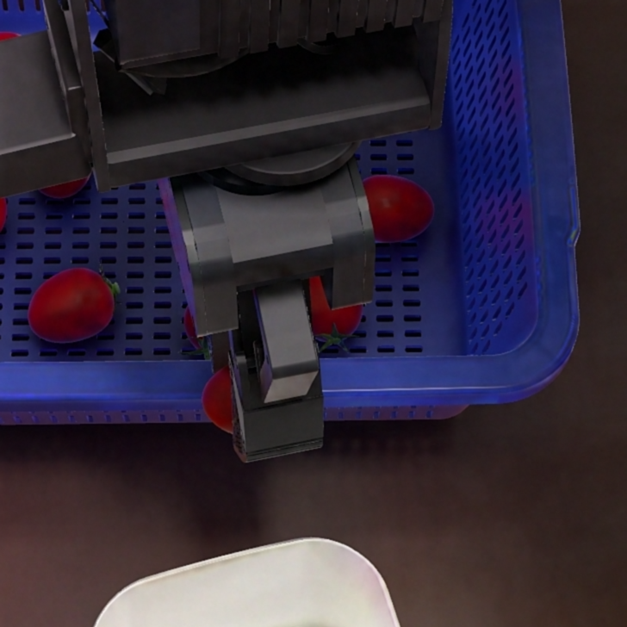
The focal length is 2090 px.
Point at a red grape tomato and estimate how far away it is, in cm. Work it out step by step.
Pixel: (67, 292)
Edges: (28, 320), (119, 289)
Size in the image = sqrt((119 - 28)^2 + (320 - 289)^2) = 96 px
Physical size ≈ 4.0 cm
Distance = focal length * physical size / size in the image = 2090 * 4.0 / 96 = 87.1 cm
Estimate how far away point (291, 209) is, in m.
0.59
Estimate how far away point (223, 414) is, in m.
0.73
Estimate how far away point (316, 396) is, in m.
0.67
